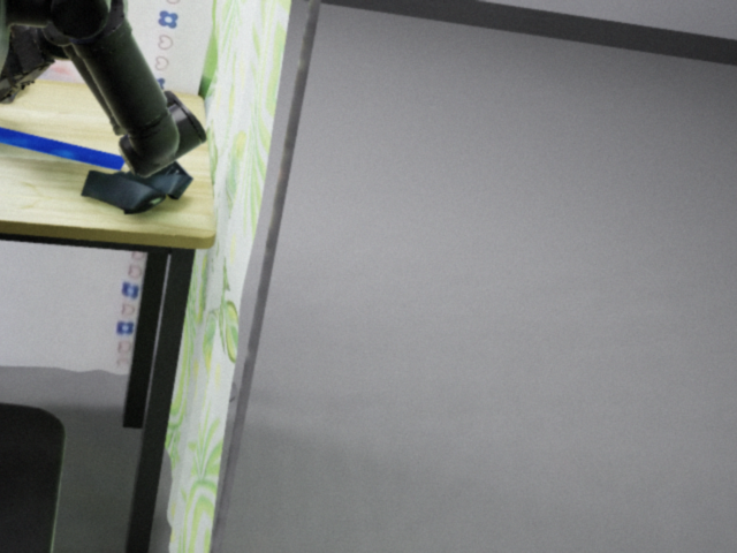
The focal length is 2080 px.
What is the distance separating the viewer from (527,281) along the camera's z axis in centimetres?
497.2

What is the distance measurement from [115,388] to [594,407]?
1.058 m

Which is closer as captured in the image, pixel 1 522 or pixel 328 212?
pixel 1 522

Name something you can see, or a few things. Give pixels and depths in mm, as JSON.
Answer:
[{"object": "blue resistance band", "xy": [111, 159], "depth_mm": 3631}]

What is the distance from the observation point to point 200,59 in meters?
3.848

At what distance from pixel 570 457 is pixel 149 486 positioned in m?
1.029

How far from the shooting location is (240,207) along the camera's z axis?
3.187 m

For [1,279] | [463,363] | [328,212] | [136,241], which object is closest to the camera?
[136,241]

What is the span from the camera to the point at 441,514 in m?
4.164

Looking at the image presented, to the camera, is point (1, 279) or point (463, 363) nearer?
point (1, 279)

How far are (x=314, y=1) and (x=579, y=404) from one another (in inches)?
76.17

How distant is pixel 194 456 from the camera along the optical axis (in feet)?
11.642

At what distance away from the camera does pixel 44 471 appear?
3.541 metres

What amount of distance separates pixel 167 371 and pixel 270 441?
0.650 meters

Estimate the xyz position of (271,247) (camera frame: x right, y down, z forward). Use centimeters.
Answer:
(-14.3, -4.3, 304.9)

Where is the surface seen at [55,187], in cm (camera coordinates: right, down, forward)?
(-53.0, -15.1, 352.6)

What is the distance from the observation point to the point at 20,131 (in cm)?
365.5

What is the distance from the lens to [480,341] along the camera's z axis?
15.475 feet
